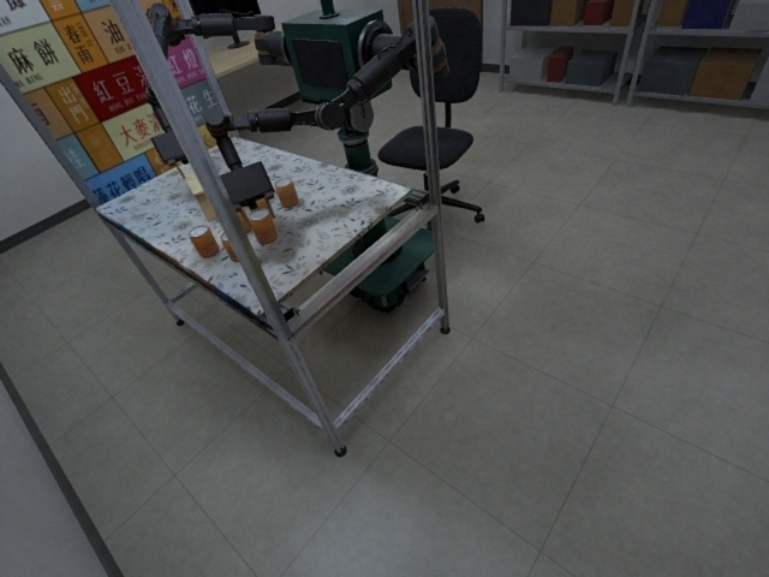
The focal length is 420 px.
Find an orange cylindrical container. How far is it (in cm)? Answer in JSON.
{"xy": [200, 238], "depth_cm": 128.0}
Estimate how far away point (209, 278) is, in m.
1.260
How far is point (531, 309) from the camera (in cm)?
195.8
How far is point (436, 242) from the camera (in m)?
1.587
